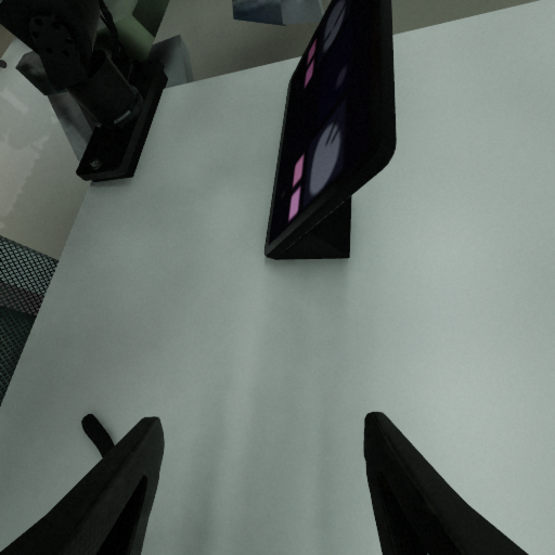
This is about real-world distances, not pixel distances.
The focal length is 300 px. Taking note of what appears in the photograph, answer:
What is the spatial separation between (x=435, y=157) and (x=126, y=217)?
1.072ft

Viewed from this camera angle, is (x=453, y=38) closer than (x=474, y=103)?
No

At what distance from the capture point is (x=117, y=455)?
0.243 ft

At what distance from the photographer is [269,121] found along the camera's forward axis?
0.34 m

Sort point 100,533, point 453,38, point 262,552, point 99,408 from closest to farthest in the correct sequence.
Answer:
point 100,533 < point 262,552 < point 99,408 < point 453,38

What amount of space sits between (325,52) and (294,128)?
0.06m

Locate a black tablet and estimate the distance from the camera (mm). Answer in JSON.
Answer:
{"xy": [323, 117], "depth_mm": 217}

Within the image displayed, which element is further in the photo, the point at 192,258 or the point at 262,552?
the point at 192,258

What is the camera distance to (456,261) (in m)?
0.23

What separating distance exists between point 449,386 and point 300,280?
130 mm

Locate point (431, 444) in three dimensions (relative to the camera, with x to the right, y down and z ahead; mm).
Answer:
(96, 105, 188)

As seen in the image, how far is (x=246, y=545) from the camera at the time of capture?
19.5 cm

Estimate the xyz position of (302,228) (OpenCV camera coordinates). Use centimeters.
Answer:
(1.8, -3.4, 20.8)

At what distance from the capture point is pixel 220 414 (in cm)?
23.2

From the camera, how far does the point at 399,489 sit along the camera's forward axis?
72mm

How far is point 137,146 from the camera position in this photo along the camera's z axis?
1.246 ft

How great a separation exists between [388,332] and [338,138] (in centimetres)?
13.8

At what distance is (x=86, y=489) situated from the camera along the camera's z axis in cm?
6.4
